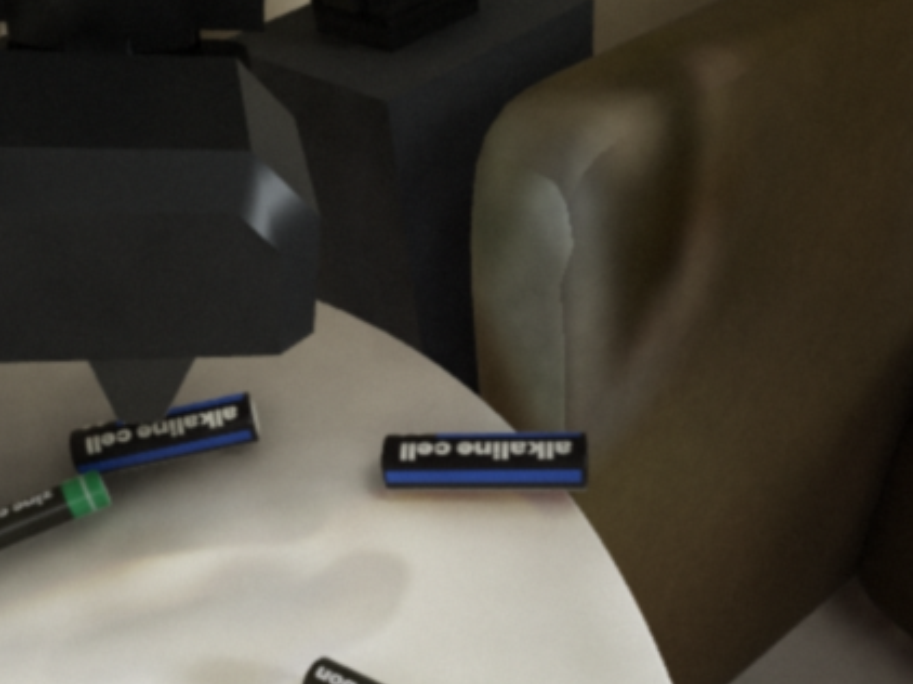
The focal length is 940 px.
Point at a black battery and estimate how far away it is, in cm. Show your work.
Location: (169, 442)
Edges: (71, 455), (257, 416)
Size in pixels = √((257 - 71)² + (455 - 416)²) = 190 px
Physical size ≈ 5.0 cm
Depth = focal length · physical size / size in pixels = 940 · 5.0 / 190 = 24.7 cm
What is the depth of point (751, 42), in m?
0.41
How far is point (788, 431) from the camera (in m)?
0.60
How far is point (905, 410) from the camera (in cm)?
71.5
